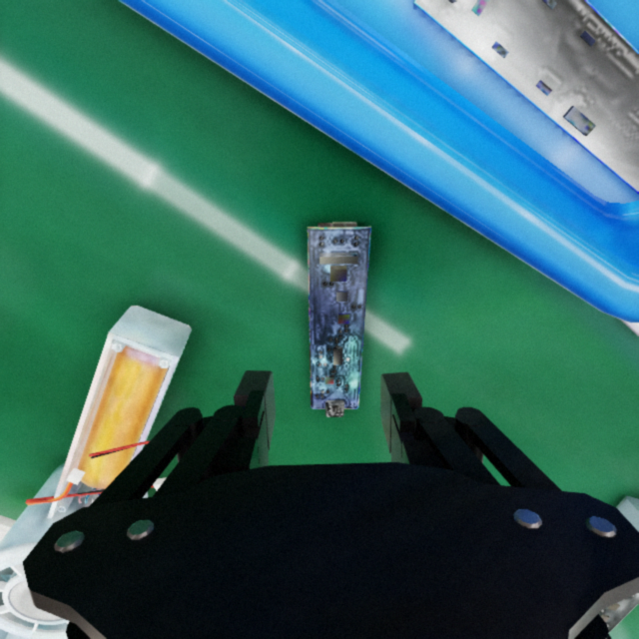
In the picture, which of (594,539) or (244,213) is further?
(244,213)

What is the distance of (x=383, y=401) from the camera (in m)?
0.129

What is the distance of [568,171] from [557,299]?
0.213 feet

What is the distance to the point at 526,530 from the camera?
6.4 cm

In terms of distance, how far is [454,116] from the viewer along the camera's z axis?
0.373 ft

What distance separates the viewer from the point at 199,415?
10.5 cm

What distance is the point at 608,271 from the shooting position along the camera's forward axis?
114 mm

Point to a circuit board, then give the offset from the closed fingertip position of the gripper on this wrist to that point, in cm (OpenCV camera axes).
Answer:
(346, 311), offset (0.9, -2.7, 3.8)

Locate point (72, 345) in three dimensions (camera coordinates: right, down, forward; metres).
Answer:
(-0.108, 0.012, 0.188)

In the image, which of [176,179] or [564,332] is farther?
[564,332]

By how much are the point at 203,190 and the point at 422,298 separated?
9.4 cm

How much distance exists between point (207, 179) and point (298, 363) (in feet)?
0.286

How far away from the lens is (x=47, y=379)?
7.81 inches

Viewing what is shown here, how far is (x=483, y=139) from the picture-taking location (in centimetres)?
11.5

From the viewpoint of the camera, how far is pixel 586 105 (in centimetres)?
11.6

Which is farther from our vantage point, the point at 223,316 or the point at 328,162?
the point at 223,316

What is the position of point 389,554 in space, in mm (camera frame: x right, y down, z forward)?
(10, 33, 61)
